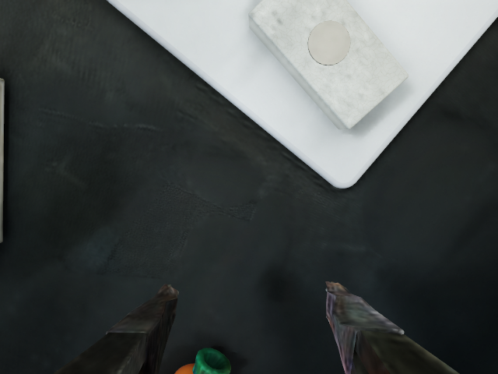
The off-center distance of the point at (176, 185) from the gripper centerline is 42 mm left.
The separation between the fingertips and the point at (315, 292) measures 87 mm.
The fingertips would come level with the point at (317, 243) after a forward move of 63 mm.
